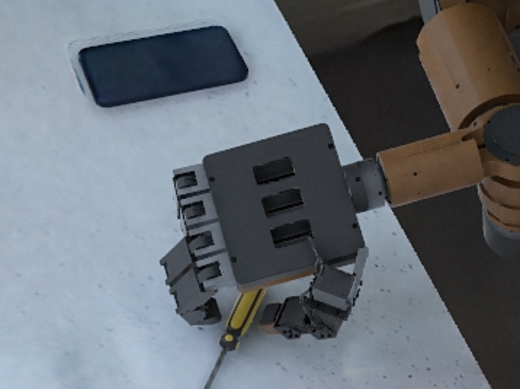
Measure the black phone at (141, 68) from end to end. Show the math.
Real size ≈ 17.4 cm
Edges: (85, 79), (239, 51)
Size in the image = √((239 - 85)² + (79 - 51)²) = 157 px
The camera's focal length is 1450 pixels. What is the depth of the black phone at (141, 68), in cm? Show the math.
Distance = focal length · real size / size in the image = 1450 · 17.4 / 157 = 160.7 cm
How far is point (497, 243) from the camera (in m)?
1.368
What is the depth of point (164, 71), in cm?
159.3
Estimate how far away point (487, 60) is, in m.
1.376
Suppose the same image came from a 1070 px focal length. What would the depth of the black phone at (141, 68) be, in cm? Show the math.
Distance = focal length · real size / size in the image = 1070 · 17.4 / 157 = 118.6 cm
